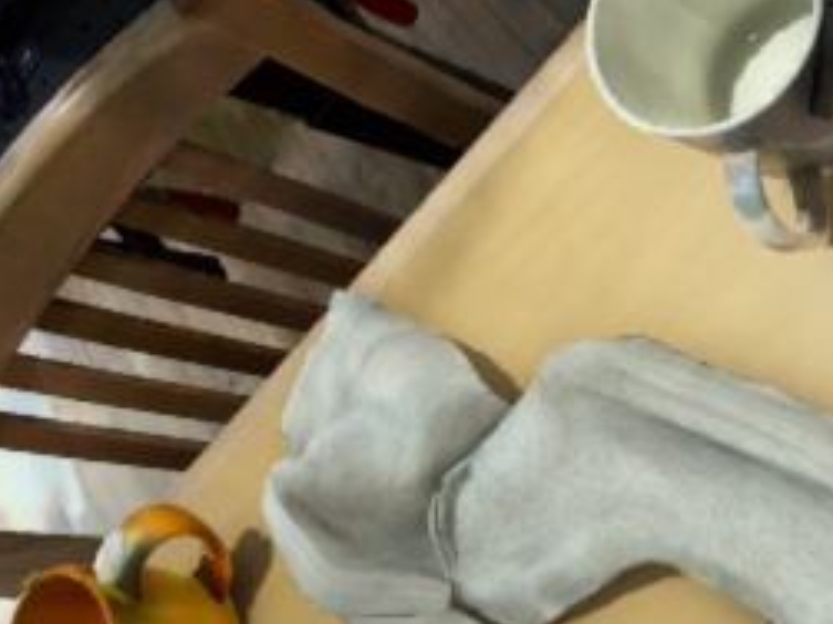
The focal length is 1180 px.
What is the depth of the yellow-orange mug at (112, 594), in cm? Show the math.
Real size ≈ 10.2 cm
Opposite edges: (23, 594), (228, 594)
Apparent size = 228 − 23 = 205 px
Distance = focal length × real size ÷ apparent size = 1180 × 10.2 ÷ 205 = 58.7 cm
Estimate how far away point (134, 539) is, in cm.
56.0
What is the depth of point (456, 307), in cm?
57.2
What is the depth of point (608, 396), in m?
0.457
